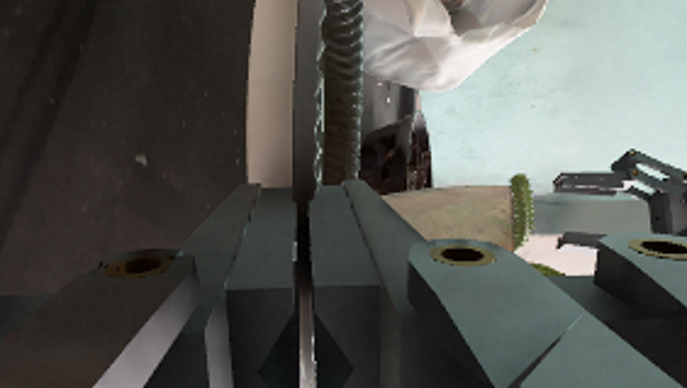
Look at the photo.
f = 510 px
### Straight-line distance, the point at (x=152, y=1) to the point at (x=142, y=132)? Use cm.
Straight line: 5.2 centimetres.

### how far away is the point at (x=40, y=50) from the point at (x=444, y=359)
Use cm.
Best guess: 13.7 centimetres.

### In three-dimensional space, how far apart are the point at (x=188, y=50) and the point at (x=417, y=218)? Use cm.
The distance is about 17.5 centimetres.

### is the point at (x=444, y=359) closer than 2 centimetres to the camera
no

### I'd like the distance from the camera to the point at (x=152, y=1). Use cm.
It's about 19.7 centimetres away.

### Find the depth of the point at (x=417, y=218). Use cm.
Roughly 33.0 centimetres.

